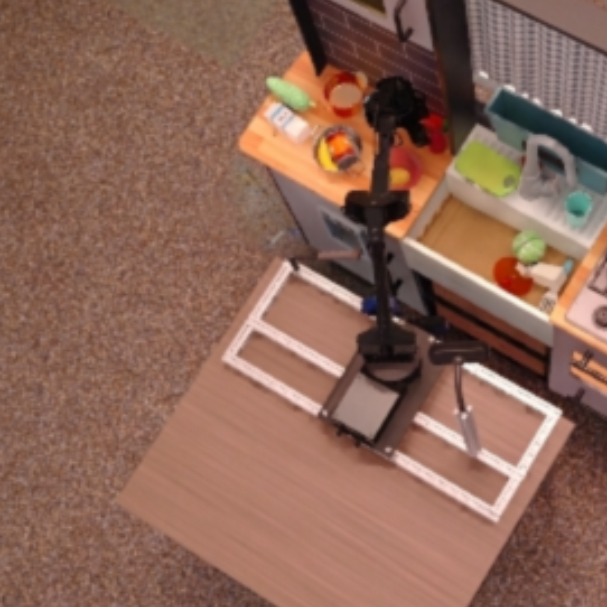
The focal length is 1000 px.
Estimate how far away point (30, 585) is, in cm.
237.9
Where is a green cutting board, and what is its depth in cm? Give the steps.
Position in the image: (475, 162)
Edge pixels: (461, 152), (517, 187)
Size in pixels = sqrt((517 - 461)^2 + (187 - 152)^2) = 66 px
Real size: about 12.9 cm
Depth = focal length * real size / size in pixels = 1000 * 12.9 / 66 = 195.5 cm
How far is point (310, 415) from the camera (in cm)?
184.9
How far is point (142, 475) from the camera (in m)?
1.854
